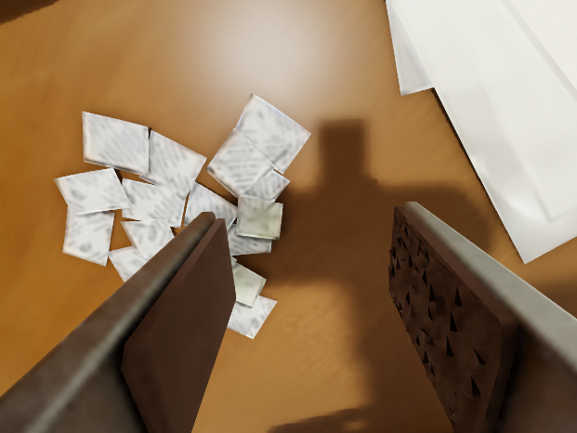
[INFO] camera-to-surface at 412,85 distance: 17.9 cm
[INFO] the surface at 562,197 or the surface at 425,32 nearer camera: the surface at 425,32
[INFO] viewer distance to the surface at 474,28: 16.3 cm
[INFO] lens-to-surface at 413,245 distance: 6.6 cm
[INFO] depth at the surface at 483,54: 16.7 cm
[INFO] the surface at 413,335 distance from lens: 6.7 cm
